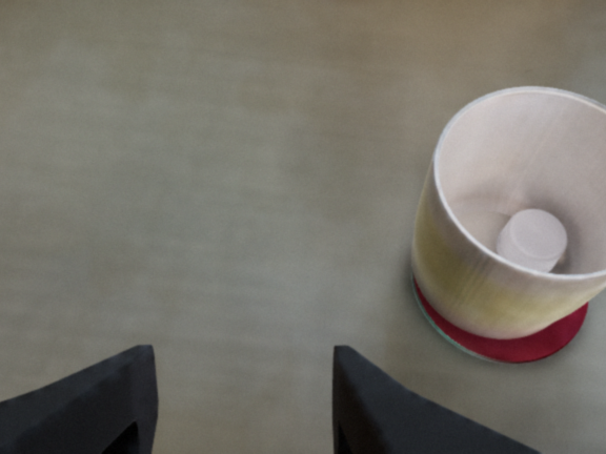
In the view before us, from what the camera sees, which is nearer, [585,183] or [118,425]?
[118,425]

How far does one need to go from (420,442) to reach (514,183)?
0.987 feet

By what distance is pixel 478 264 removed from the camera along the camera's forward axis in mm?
259

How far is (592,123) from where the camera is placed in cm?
29.3

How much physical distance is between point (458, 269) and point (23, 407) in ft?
0.723

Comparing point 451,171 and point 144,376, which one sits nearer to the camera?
point 144,376

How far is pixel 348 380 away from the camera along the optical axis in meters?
0.090

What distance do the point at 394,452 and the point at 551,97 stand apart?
0.263m

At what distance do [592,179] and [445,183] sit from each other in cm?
6.8

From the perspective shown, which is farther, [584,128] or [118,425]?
[584,128]

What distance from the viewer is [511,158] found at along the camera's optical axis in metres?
0.331

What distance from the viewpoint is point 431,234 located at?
0.281 meters

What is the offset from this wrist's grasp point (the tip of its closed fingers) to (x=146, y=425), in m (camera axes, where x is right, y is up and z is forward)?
(-0.016, -0.006, -0.008)

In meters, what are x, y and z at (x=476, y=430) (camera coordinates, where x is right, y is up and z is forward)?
(0.018, -0.021, 0.067)

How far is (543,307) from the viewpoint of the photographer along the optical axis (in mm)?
271

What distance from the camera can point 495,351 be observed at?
0.321 metres

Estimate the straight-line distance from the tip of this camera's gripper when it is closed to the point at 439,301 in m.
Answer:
0.208

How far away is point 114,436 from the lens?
9.3cm

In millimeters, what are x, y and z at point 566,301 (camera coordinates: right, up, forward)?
(105, -30, 266)

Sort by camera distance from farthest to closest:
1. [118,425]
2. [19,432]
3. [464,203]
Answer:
[464,203]
[118,425]
[19,432]

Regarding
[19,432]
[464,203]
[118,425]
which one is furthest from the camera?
[464,203]

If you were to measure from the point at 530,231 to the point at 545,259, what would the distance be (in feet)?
0.051

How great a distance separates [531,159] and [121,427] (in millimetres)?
278

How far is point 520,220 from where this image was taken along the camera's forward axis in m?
0.331

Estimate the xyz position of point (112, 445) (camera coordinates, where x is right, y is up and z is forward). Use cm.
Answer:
(-3.0, -3.5, 10.5)

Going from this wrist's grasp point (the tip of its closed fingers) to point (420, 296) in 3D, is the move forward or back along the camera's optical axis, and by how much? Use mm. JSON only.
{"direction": "forward", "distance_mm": 214}

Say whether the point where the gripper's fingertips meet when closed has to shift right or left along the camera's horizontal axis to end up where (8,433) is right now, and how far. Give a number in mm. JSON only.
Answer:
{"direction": "left", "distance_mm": 19}
